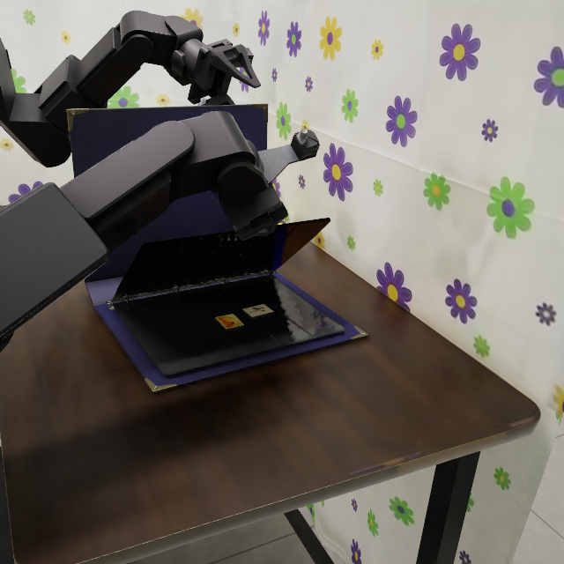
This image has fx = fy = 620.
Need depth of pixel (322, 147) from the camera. 1119 millimeters.
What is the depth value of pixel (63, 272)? 519 millimeters.
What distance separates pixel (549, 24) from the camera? 661 millimeters.
